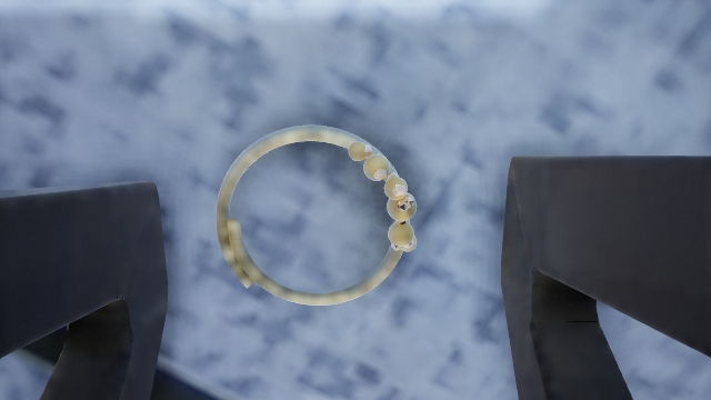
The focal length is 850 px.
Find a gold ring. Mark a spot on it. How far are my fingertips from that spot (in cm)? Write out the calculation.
Where the fingertips would meet: pixel (332, 231), depth ≈ 8.9 cm
Gold ring: pixel (232, 253), depth ≈ 9.7 cm
Ahead = object depth - fingertip depth = 9.7 - 8.9 = 0.8 cm
Right of the fingertips ≈ -1.2 cm
Down from the fingertips ≈ 0.3 cm
Straight-line distance = √(ahead² + right² + down²) = √(0.8² + (-1.2)² + 0.3²) = 1.5 cm
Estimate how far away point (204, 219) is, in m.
0.096
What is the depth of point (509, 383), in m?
0.106
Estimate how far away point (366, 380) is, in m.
0.104
